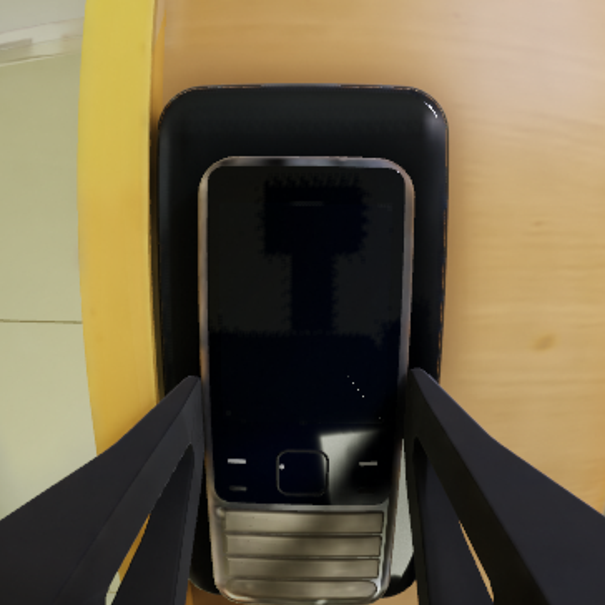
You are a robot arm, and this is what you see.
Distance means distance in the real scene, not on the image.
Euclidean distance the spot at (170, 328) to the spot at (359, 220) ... 2.1 in
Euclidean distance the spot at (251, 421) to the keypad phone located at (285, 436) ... 0.3 in
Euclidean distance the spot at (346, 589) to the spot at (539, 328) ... 3.3 in
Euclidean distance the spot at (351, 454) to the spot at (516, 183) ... 3.1 in
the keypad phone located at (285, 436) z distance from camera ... 4.4 in
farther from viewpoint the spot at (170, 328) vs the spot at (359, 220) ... the spot at (170, 328)
